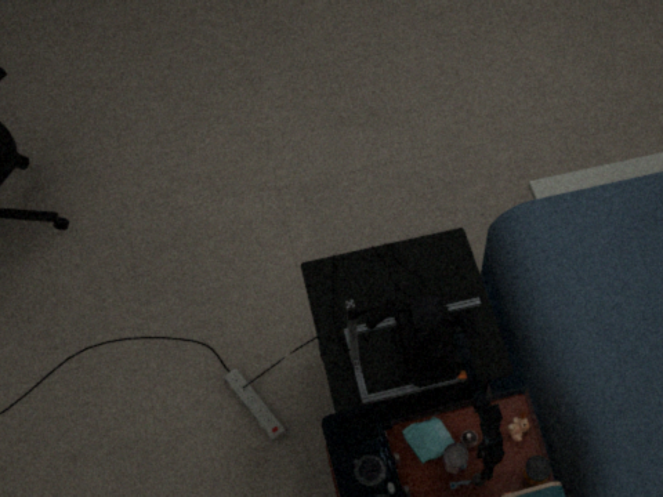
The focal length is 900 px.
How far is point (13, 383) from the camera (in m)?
3.216
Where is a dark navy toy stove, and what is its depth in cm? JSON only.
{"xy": [366, 471], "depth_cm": 231.2}
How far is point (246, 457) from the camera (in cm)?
307.5
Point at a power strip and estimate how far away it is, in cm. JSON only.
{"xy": [254, 403], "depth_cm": 313.8}
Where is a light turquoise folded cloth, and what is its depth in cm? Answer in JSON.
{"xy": [428, 443], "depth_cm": 238.8}
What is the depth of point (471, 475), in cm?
235.4
